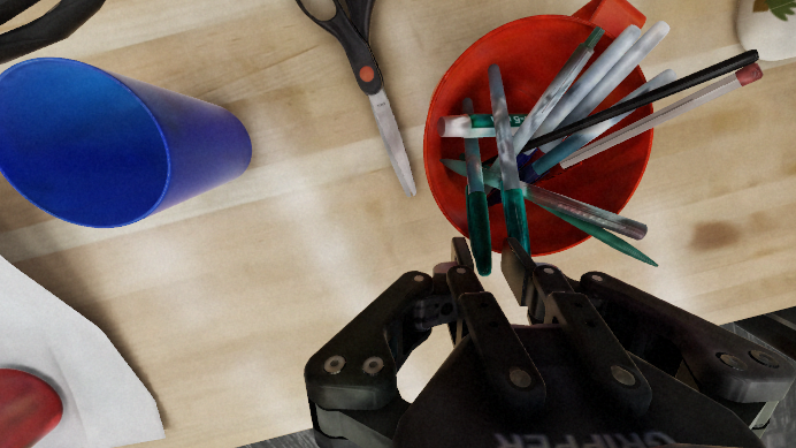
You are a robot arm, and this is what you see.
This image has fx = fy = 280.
(1) What is the remaining forward travel for the fingers to reach the green pen located at (592, 228), in millimetres? Format: JSON
Solution: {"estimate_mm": 10}
(2) How close are the fingertips to the black pen located at (548, 138), distance-wise, in millimetres? Format: JSON
Solution: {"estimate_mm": 87}
(3) What left/right and up/down correction puts the blue plastic cup located at (90, 123) dead ahead of the jaws, in millimetres? Format: JSON Use signs: + is right and up.
Solution: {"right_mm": -235, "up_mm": 71}
(4) If the jaws kept going straight ahead, would they pass within 30 mm of the green pen located at (592, 228)? Format: JSON
Solution: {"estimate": false}
(5) image from the wrist: is it up or down to get on pixel (56, 377)
Format: JSON
Solution: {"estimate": "down"}
